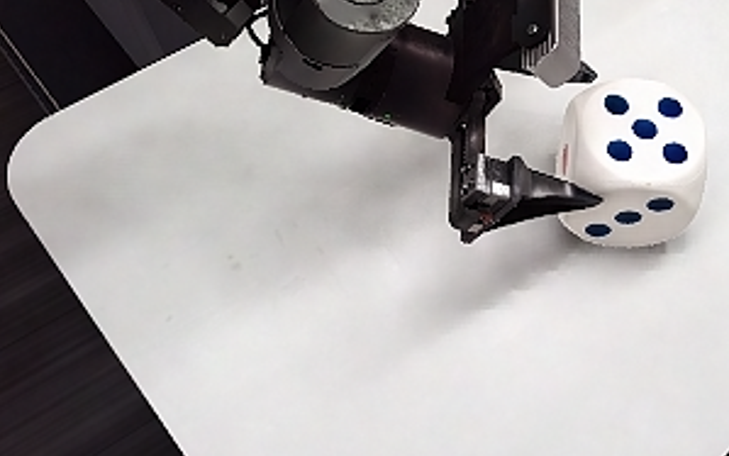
From where the picture was taken, the spot at pixel (703, 137) is about 56 cm away.
Going straight from the white die seen at (637, 142) to the spot at pixel (227, 447) covers 30 cm.
Relative to the camera, the white die seen at (637, 142) sits at a depth of 56 cm.
Out of the spot at pixel (110, 323) and the spot at pixel (442, 10), closest to the camera is the spot at pixel (110, 323).
In terms of distance to the camera, between the spot at pixel (549, 128) and the spot at pixel (227, 447) the larger belongs to the spot at pixel (549, 128).
The image puts the spot at pixel (376, 159) at a depth of 65 cm.
The segment joining the spot at pixel (110, 323) and the spot at pixel (442, 10) has a length of 32 cm.
Along the camera's viewing axis, the spot at pixel (459, 393) is 57 cm out.
